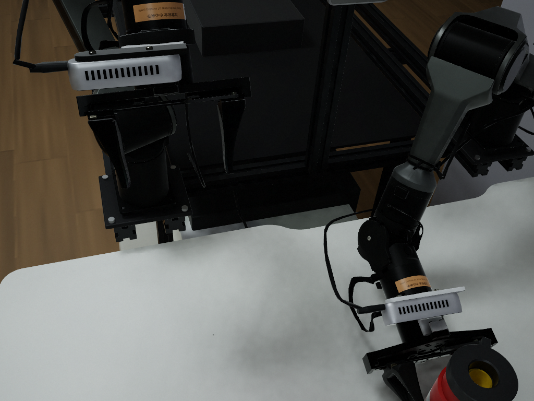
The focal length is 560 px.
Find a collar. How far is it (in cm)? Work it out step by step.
Position in the image: (505, 370)
Edge pixels: (445, 368), (513, 368)
Apparent size = 513 − 445 = 68 px
Actual size ≈ 6.8 cm
Distance = focal length × actual size ÷ apparent size = 560 × 6.8 ÷ 68 = 56.0 cm
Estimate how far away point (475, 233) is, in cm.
88.7
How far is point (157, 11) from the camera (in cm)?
49.8
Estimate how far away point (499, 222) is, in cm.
90.9
